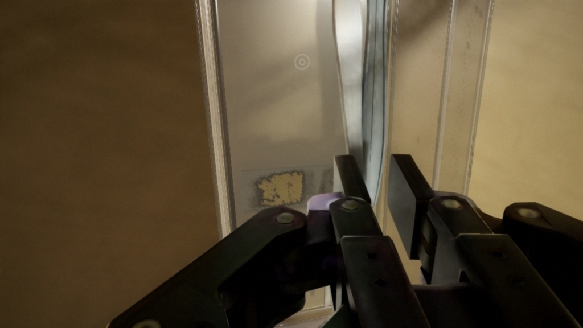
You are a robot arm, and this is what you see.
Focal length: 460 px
need the TCP aimed at the utensil, camera frame up or down?

Up

Do you know how far the fingertips are from the spot at 184,165?

72 mm

lateral/vertical alignment correction for the spot at 176,137

Left: 73 mm, up: 14 mm

